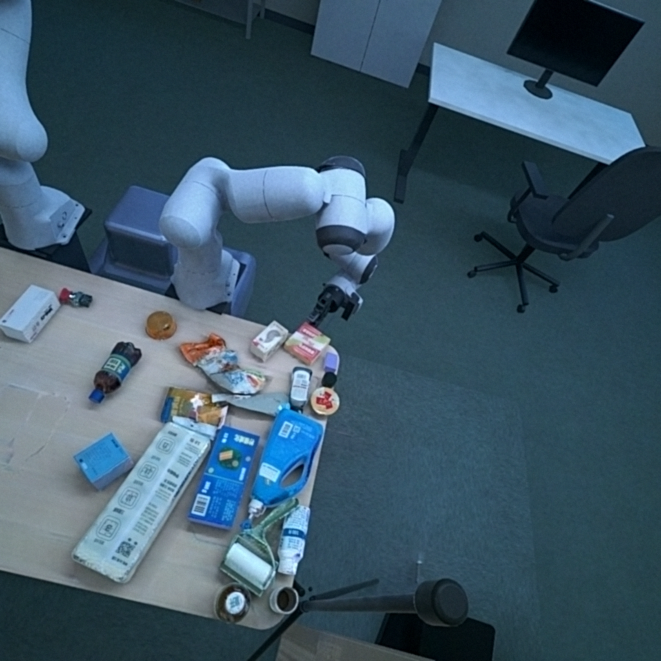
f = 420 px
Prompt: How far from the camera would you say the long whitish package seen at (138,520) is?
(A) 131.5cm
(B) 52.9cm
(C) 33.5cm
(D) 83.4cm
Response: (D)

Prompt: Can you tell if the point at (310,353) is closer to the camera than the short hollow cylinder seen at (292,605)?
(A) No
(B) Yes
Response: (A)

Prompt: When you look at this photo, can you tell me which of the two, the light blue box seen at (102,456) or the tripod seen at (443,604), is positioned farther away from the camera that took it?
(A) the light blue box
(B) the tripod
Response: (A)

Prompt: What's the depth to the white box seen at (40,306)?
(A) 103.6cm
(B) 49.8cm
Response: (A)

